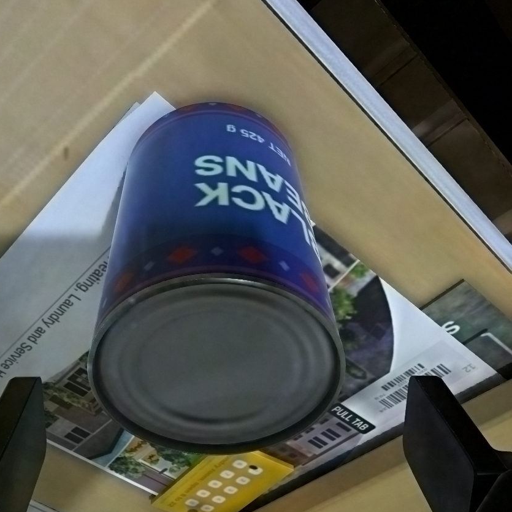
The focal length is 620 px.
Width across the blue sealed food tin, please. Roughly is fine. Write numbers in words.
Seven centimetres.
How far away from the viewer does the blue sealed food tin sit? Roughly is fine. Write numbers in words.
Seventeen centimetres.
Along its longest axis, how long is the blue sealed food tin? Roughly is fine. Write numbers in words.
Thirteen centimetres.
